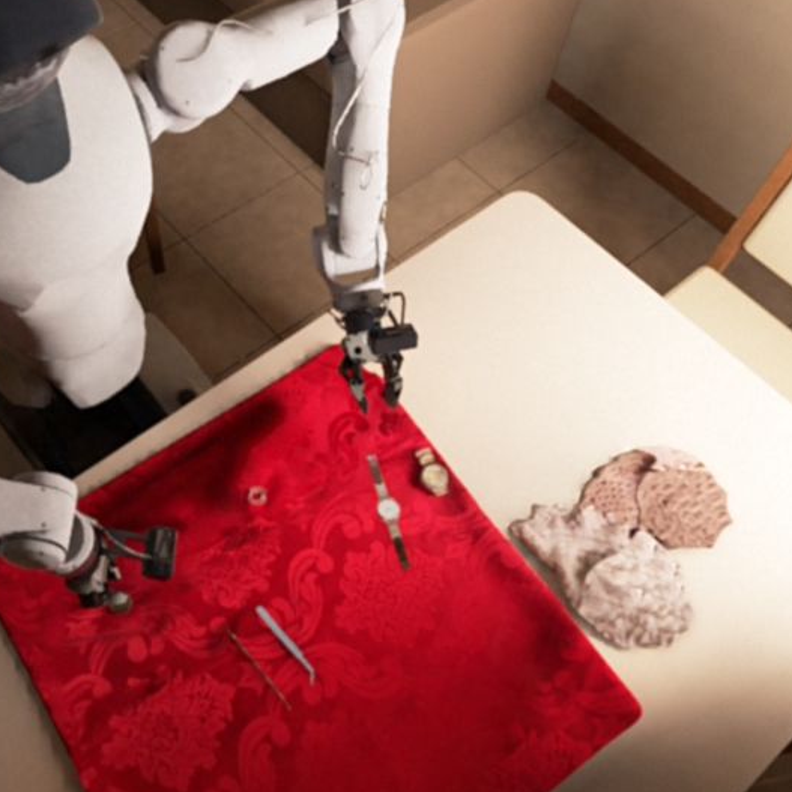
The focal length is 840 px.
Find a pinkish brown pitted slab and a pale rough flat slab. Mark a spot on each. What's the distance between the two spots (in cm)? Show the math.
Pinkish brown pitted slab: at (657, 501), depth ≈ 136.0 cm
Pale rough flat slab: at (657, 610), depth ≈ 129.1 cm
Gap in the image plane ≈ 16.8 cm
Depth gap = 136.0 - 129.1 = 6.9 cm
Straight-line distance = sqrt(gap in the image plane^2 + depth gap^2) = sqrt(16.8^2 + 6.9^2) = 18.2 cm
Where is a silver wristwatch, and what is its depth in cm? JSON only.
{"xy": [383, 505], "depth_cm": 135.9}
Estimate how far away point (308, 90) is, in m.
2.541
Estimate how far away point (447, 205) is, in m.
2.696
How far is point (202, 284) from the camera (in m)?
2.517
